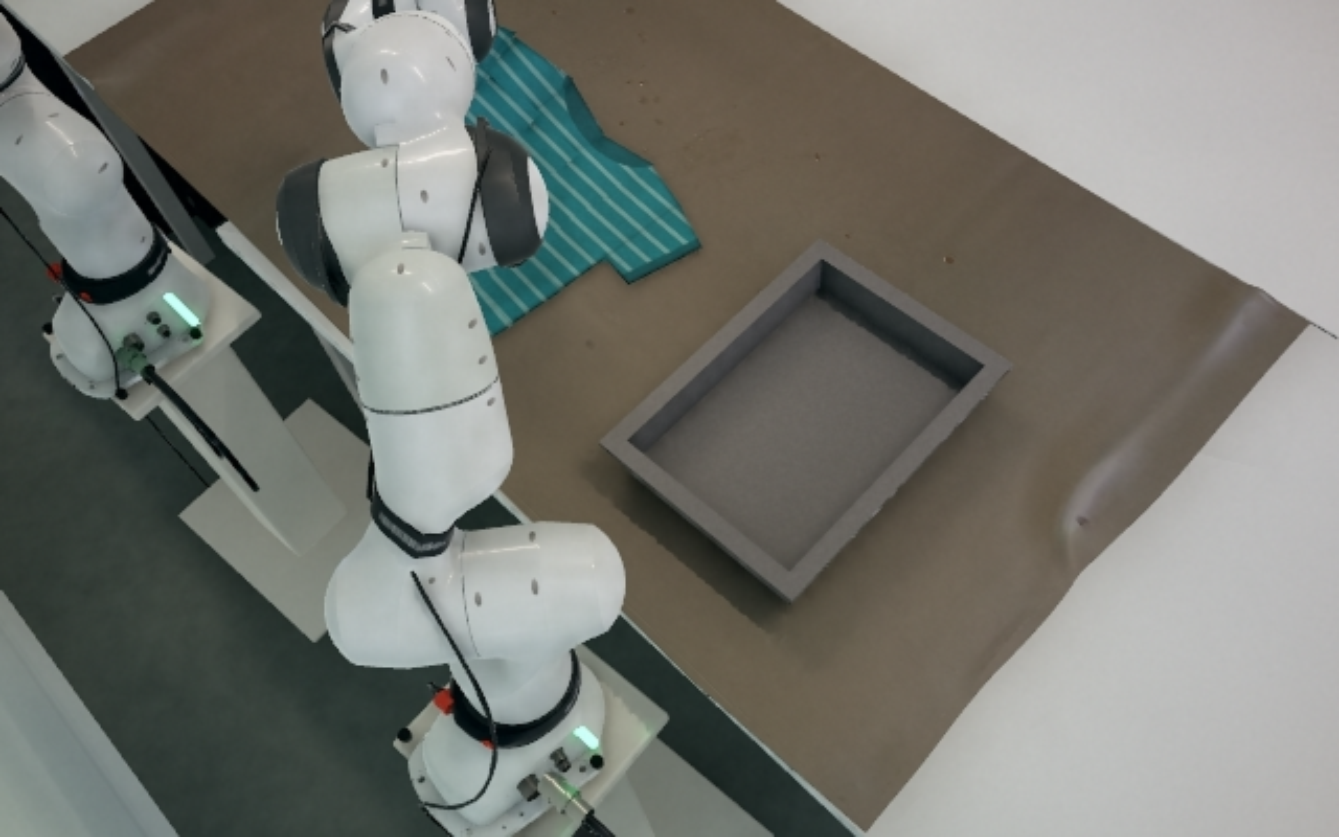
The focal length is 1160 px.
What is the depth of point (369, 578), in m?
0.947
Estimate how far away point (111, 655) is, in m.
2.067
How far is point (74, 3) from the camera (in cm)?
183.2
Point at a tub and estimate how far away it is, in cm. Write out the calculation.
Location: (743, 448)
Endpoints: (722, 326), (897, 490)
Apparent size = √((897 − 722)² + (490 − 326)²) = 240 px
Real size ≈ 27.8 cm
Distance from the camera = focal length × real size ÷ apparent size = 1160 × 27.8 ÷ 240 = 134.4 cm
